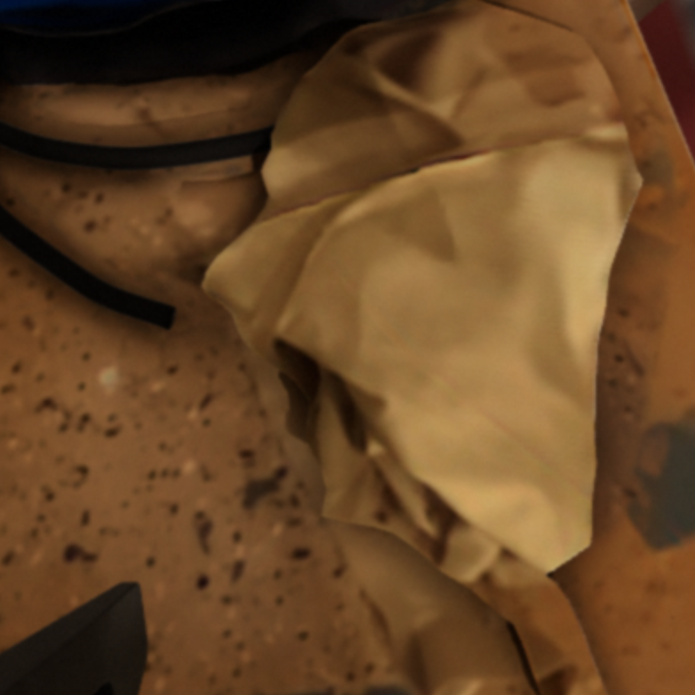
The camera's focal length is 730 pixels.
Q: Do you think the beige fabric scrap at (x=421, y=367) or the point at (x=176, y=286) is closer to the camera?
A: beige fabric scrap at (x=421, y=367)
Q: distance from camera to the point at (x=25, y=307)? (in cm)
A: 20.8
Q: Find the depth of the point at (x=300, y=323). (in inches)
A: 7.3
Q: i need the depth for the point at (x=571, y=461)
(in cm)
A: 17.9
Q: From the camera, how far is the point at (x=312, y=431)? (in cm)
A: 18.7
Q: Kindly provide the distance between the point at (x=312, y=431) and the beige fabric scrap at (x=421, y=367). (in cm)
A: 3.3
